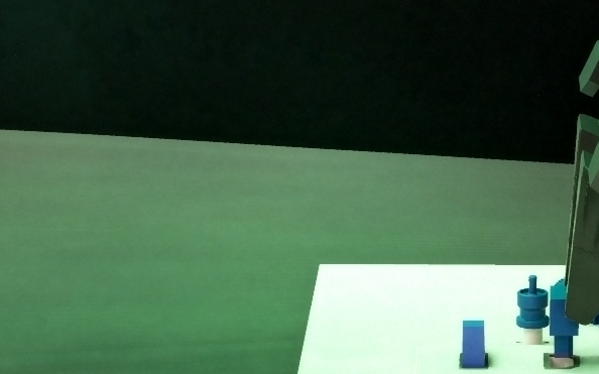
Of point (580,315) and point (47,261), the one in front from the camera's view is point (580,315).
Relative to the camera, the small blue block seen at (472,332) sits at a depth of 1.38 meters.
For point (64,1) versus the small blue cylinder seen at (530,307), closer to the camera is the small blue cylinder seen at (530,307).
